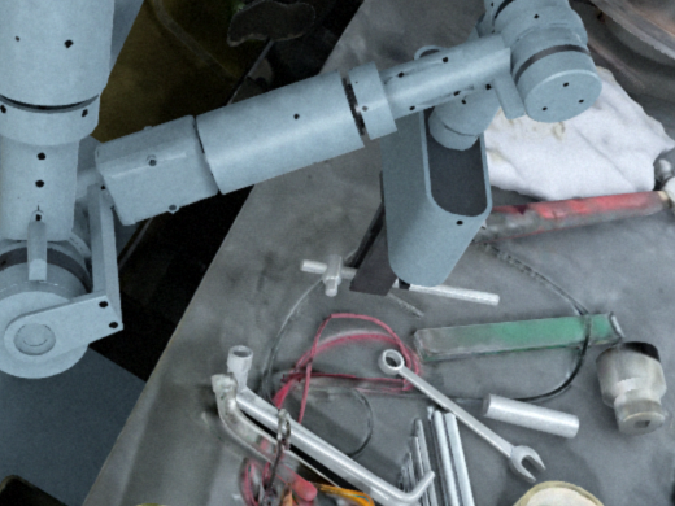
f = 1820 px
(1) Does the point at 20,226 lie farther from the camera than the red handled hammer at 578,216?
Solution: No.
(2) Estimate the camera's range to the large grey socket at 622,374. Use meters. No need to be exact. Reply in plain English.
Solution: 1.5 m, roughly.
(3) Tell me how far into the scene the point at 473,34 sits, measured from the camera. Use meters. No need to be exact. Reply in plain English.
Solution: 1.2 m from the camera.
(4) distance camera the point at 525,138
Use meters. No need to be exact. Reply in plain English.
Solution: Somewhere near 1.6 m.
(5) How far from the red handled hammer at 578,216 is the large grey socket at 622,374 (meters)? No need to be exact. Reply in plain English.
Solution: 0.2 m
(6) farther from camera: the point at 375,223 than the point at 650,158?
Solution: No.
